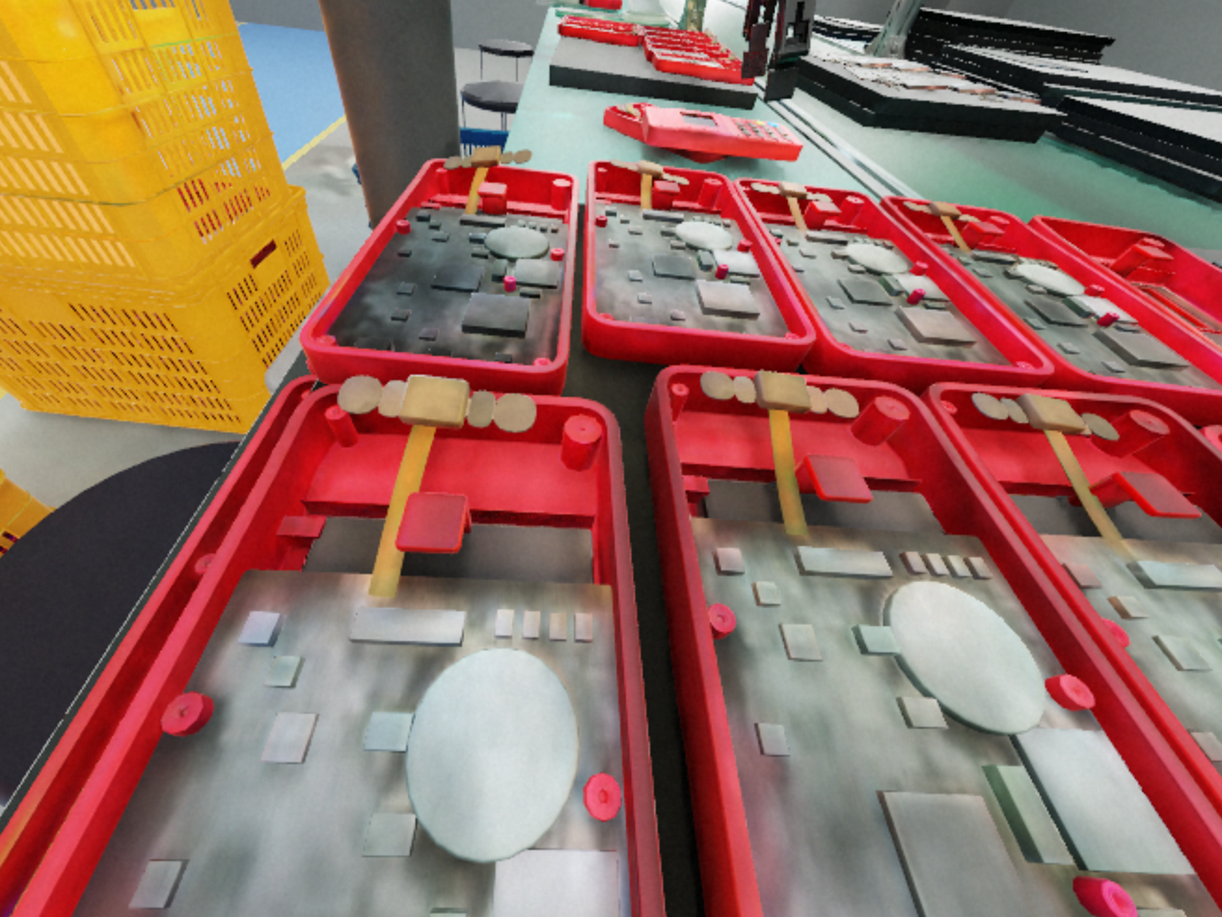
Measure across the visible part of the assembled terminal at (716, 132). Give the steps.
Real span: about 12.7 cm
Opposite edges: (642, 124), (802, 143)
Span in the image = sqrt((802 - 642)^2 + (143 - 124)^2) = 161 px
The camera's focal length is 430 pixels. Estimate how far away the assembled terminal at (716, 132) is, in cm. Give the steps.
Depth = focal length * real span / span in the image = 430 * 12.7 / 161 = 33.9 cm
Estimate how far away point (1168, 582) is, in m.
0.077
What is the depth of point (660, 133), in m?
0.336
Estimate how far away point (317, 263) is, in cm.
113.1
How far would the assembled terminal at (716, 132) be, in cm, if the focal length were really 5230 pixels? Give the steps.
Depth = focal length * real span / span in the image = 5230 * 12.7 / 161 = 412.6 cm
